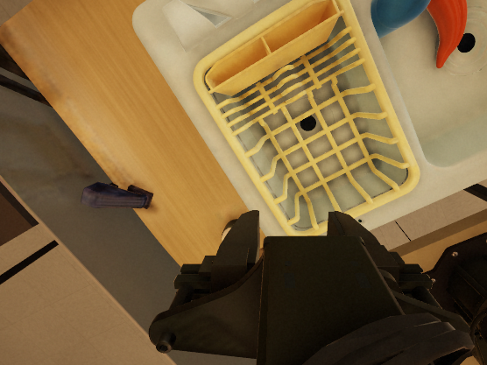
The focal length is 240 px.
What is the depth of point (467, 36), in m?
0.251
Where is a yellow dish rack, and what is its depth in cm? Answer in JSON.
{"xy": [264, 55], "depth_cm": 21.2}
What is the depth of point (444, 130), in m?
0.256
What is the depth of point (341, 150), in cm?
26.2
